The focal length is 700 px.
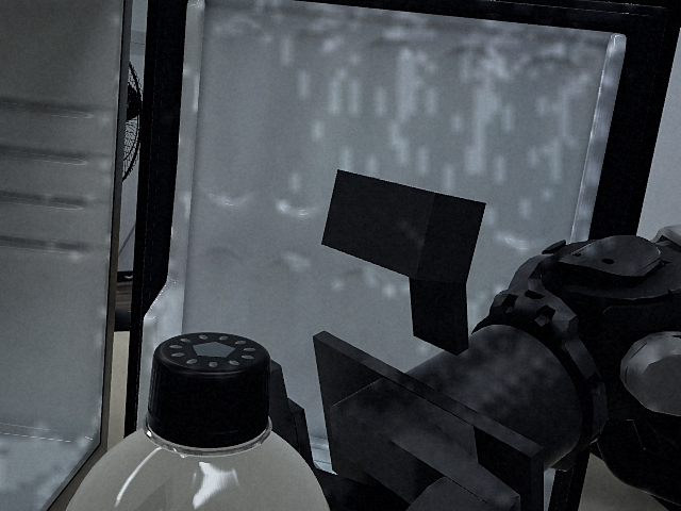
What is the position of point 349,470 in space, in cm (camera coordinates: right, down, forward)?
(0.4, 8.6, 28.1)

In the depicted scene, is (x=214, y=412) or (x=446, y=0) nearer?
(x=214, y=412)

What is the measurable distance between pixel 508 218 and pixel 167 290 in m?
0.289

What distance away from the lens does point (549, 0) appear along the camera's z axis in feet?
1.702

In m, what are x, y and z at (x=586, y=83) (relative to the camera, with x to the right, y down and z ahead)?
(0.187, -0.131, 0.529)

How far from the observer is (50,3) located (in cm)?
56.1

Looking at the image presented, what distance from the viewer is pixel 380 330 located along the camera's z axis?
1.952 feet

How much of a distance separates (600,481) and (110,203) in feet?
1.904

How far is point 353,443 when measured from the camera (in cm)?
22.4

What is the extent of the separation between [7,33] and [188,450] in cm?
51.4

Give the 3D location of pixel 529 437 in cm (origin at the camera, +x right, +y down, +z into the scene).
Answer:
(6.4, 6.1, 23.6)

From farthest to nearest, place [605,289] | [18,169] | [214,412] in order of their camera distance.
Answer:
[18,169] → [605,289] → [214,412]

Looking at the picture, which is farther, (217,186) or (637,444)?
(637,444)

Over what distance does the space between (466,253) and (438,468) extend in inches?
2.38

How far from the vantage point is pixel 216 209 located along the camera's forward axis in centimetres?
59.8

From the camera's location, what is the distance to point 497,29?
0.530 meters

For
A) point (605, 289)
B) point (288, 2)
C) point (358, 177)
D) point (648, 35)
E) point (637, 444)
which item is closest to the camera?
point (358, 177)

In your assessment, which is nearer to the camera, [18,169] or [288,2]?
[288,2]

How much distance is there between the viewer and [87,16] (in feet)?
1.845

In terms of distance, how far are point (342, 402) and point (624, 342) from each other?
0.412 ft

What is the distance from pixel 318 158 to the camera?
0.576 meters

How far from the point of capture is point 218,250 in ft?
1.991

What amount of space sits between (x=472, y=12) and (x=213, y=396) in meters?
0.443
